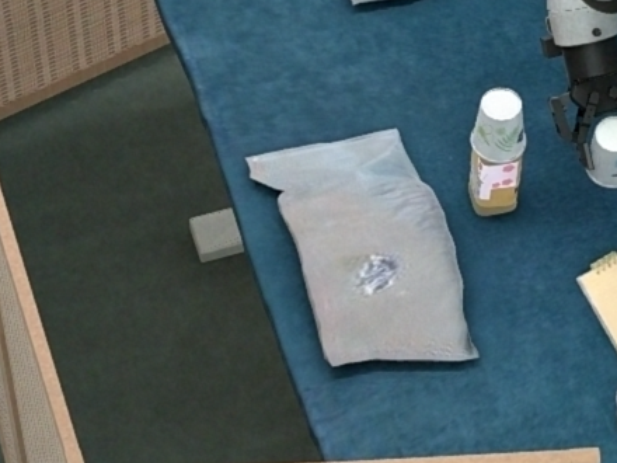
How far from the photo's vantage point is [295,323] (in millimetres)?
4481

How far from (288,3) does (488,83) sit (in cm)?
30.7

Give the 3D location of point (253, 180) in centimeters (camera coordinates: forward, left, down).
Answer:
(459.9, 7.4, -6.9)

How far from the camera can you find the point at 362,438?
439.0 centimetres

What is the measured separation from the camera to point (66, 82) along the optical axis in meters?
5.509

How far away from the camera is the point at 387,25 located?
4730 mm

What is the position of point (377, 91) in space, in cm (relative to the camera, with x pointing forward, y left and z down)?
(467.2, -9.5, -19.1)

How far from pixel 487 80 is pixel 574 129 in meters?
0.290

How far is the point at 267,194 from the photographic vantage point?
458.7 centimetres

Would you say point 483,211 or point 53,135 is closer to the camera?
point 483,211

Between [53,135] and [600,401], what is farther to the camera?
[53,135]

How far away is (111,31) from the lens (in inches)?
215.27

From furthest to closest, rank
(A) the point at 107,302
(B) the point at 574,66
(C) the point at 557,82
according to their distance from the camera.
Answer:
1. (A) the point at 107,302
2. (C) the point at 557,82
3. (B) the point at 574,66

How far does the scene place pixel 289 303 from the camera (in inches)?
177.05

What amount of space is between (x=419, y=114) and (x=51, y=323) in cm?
94.4

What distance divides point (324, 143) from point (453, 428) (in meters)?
0.457

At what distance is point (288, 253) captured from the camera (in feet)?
14.889
